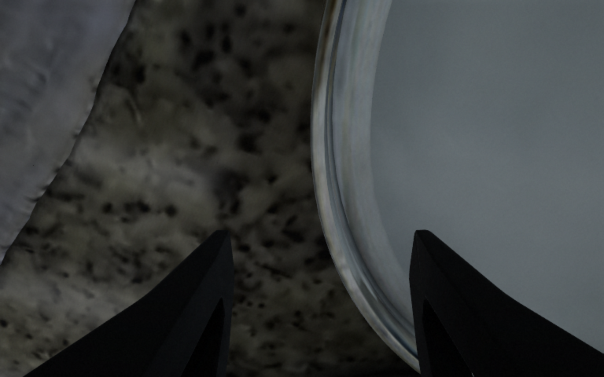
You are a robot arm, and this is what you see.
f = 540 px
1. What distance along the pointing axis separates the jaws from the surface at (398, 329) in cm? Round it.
Roughly 6 cm ahead of the tips.
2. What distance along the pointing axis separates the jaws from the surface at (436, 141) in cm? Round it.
Roughly 6 cm ahead of the tips.
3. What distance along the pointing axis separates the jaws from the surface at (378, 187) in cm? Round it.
Roughly 6 cm ahead of the tips.
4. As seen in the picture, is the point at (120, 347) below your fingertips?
Yes.
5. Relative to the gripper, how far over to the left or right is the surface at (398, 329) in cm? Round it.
About 3 cm right.
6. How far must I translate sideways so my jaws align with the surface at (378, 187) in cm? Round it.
Looks like 2 cm right.
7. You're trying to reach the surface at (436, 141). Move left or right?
right
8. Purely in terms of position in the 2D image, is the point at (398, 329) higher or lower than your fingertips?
The point at (398, 329) is lower in the 2D image.
